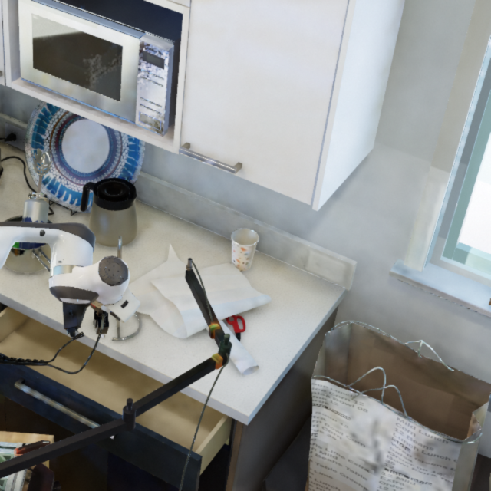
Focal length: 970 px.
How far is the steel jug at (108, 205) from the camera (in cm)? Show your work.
True size: about 21.4 cm
Edge pixels: (107, 178), (110, 246)
Apparent size = sqrt((110 - 107)^2 + (246 - 178)^2) = 68 px
Depth = focal length * true size / apparent size = 970 * 21.4 / 68 = 305.3 cm
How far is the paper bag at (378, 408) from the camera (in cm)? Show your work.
True size: about 45.7 cm
Edge pixels: (312, 404), (485, 415)
Apparent size = sqrt((485 - 312)^2 + (415 - 404)^2) = 173 px
Depth = focal length * true size / apparent size = 970 * 45.7 / 173 = 256.2 cm
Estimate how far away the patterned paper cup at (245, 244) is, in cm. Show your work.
True size: about 13.1 cm
Edge pixels: (245, 228), (245, 270)
Apparent size = 270 - 228 = 42 px
Depth = focal length * true size / apparent size = 970 * 13.1 / 42 = 302.5 cm
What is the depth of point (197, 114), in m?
2.496
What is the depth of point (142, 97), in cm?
255.7
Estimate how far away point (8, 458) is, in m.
2.528
